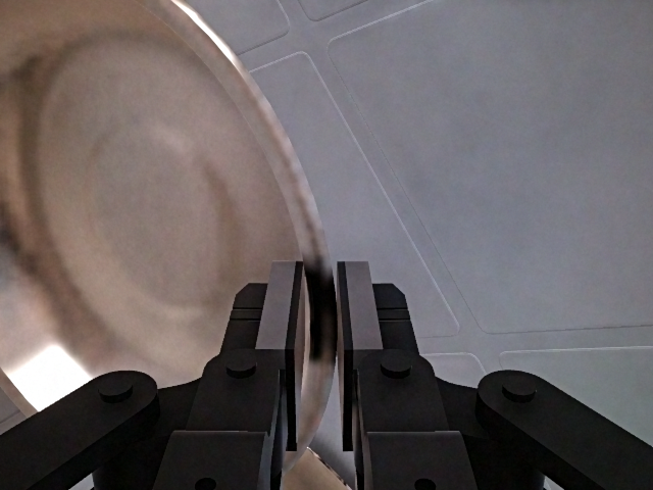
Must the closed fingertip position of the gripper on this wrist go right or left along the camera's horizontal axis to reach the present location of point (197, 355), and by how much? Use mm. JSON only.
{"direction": "left", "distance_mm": 39}

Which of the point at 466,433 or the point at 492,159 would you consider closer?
the point at 466,433

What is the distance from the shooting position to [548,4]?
173 millimetres

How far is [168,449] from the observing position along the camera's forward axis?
3.37 inches

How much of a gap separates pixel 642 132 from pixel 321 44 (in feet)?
0.32

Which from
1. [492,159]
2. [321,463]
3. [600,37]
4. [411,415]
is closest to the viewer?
[411,415]

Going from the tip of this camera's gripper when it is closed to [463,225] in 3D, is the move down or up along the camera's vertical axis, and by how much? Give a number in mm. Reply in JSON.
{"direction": "up", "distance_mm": 21}

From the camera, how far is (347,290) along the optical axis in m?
0.14

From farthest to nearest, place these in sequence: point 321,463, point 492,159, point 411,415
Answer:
point 321,463, point 492,159, point 411,415

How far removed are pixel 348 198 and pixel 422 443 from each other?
0.15 m

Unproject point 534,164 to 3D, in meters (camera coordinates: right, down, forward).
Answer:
(0.057, -0.022, 0.191)

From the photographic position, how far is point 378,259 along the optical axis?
23.3cm

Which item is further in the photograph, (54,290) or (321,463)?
(321,463)

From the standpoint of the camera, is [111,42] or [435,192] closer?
[111,42]

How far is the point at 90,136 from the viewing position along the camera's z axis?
204mm

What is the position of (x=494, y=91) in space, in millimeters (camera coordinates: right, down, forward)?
(46, -42, 189)

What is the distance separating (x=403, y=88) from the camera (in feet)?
0.67

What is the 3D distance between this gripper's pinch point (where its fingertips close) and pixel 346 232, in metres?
0.09

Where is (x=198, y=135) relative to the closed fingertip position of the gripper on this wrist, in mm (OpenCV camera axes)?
(-32, -44, 35)

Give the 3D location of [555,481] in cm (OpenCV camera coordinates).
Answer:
(3.1, 3.2, 9.3)

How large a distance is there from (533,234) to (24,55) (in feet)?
0.51

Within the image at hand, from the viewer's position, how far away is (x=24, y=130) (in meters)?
0.22

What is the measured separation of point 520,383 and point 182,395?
0.05 meters

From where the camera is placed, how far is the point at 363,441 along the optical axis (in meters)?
0.10

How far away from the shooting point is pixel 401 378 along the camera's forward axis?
0.11m

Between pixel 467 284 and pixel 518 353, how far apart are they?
2.7cm

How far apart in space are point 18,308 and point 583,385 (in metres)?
0.18
